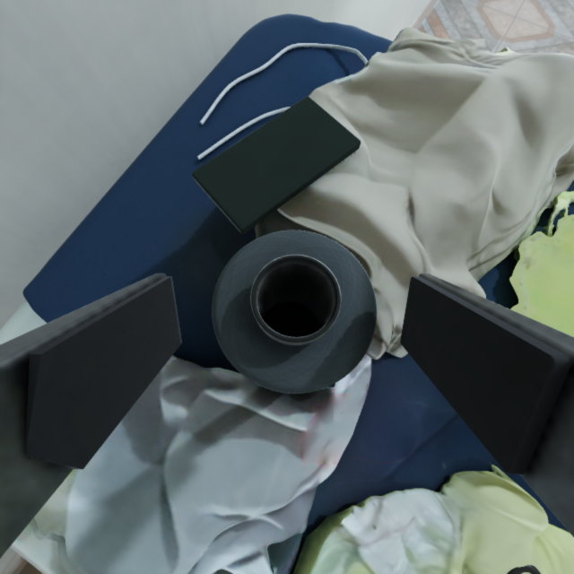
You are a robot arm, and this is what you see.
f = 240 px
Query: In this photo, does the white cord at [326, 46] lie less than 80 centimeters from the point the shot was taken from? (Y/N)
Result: Y
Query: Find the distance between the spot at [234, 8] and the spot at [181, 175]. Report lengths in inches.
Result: 13.1
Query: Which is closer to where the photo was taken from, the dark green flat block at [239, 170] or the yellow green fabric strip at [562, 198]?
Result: dark green flat block
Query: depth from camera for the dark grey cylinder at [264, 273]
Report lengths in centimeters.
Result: 9.3
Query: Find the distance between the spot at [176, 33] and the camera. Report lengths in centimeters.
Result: 34.0
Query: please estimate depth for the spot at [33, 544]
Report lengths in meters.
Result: 0.203
